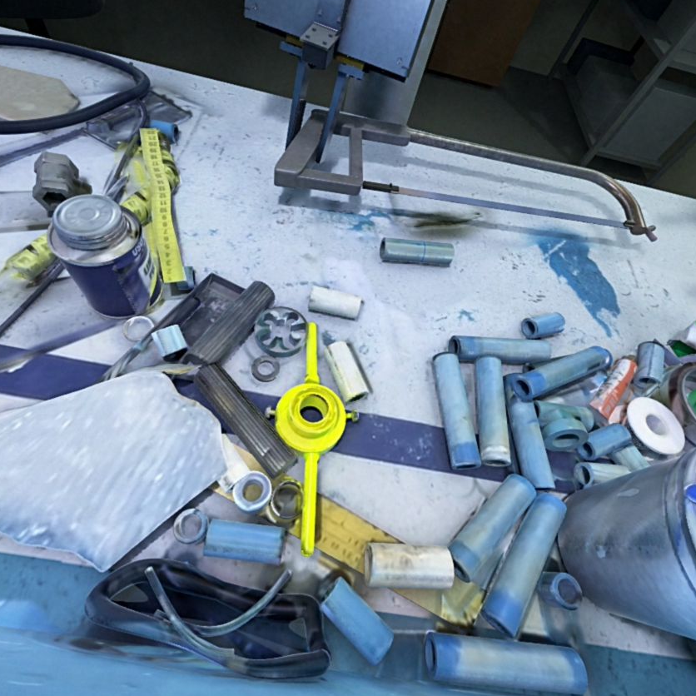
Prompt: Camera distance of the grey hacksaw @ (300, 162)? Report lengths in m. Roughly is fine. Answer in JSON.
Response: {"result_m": 0.39}

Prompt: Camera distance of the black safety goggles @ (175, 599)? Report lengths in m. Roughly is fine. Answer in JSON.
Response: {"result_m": 0.23}

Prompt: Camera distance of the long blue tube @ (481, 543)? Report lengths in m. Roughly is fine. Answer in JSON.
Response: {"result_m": 0.28}

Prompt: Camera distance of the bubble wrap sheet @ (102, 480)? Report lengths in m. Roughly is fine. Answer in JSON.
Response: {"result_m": 0.24}

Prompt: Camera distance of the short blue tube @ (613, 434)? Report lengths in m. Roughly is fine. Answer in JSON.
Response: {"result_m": 0.35}

